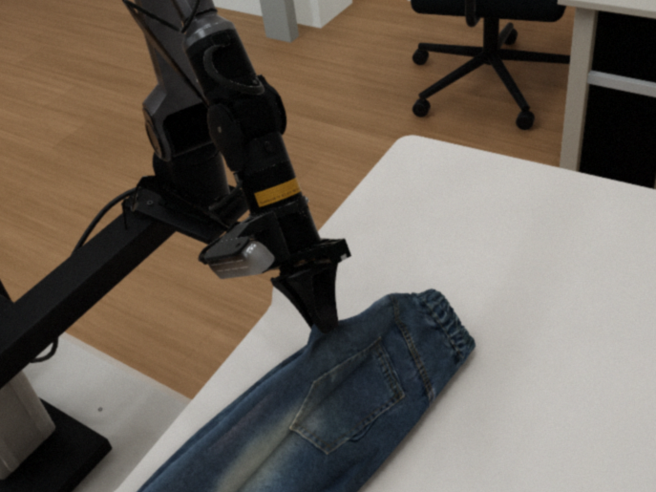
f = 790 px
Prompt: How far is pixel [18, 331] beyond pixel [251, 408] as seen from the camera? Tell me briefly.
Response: Roughly 220 millimetres farther from the camera.

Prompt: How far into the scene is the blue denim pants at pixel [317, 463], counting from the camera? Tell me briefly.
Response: About 835 millimetres from the camera.

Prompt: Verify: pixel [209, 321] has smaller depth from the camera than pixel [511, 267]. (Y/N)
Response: N.

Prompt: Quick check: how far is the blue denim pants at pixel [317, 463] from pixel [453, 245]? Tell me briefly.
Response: About 431 millimetres apart.

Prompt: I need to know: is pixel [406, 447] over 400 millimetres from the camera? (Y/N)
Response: Y.

